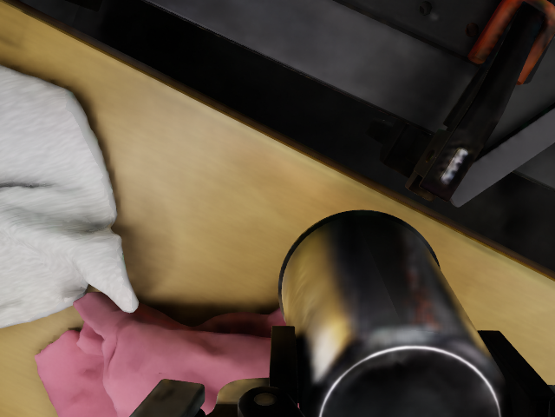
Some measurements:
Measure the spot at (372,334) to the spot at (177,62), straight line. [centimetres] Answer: About 94.7cm apart.
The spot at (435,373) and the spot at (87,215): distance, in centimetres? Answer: I'd say 22.6cm.
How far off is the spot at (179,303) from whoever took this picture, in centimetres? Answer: 32.0cm or so.
